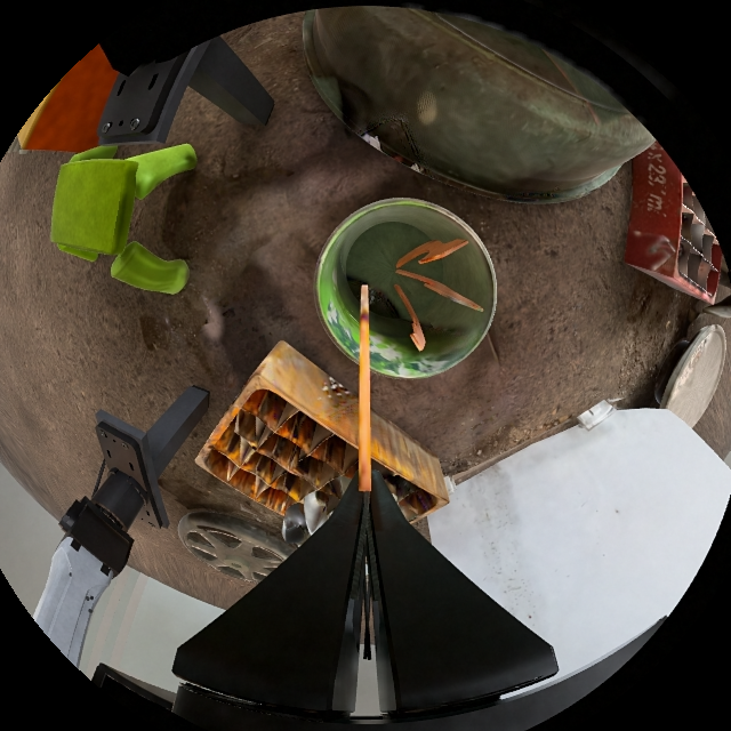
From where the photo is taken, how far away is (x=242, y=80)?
0.184 metres

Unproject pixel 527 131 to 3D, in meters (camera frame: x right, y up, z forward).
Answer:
(0.159, 0.229, 0.185)

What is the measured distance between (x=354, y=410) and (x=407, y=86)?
425mm

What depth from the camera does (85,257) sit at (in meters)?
0.314

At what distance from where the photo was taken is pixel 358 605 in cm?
6.2

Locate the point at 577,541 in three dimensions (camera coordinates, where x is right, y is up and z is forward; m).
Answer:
(0.328, -0.273, 0.300)

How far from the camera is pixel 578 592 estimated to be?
0.770 ft

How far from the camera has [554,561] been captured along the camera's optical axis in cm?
29.9

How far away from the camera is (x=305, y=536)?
17.92 inches

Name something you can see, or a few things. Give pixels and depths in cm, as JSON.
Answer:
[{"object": "spoked wheel", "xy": [230, 560], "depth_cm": 66.3}, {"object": "yellow divided crate", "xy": [279, 443], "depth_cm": 43.2}]

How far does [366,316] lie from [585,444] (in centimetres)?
55.8

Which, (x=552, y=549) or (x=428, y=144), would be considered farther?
(x=552, y=549)

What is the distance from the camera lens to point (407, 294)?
15.70 inches

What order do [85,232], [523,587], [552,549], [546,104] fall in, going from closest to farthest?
[546,104] → [85,232] → [523,587] → [552,549]

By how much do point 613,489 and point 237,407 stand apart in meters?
0.607

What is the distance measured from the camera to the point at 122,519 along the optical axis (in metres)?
0.221

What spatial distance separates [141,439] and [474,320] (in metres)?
0.376

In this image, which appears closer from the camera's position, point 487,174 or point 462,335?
point 462,335
